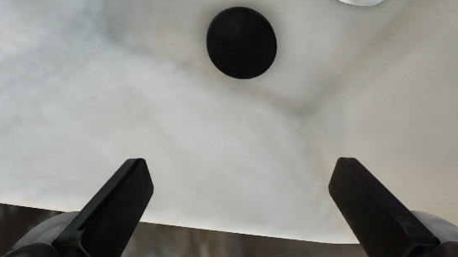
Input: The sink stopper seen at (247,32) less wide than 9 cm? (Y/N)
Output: Y
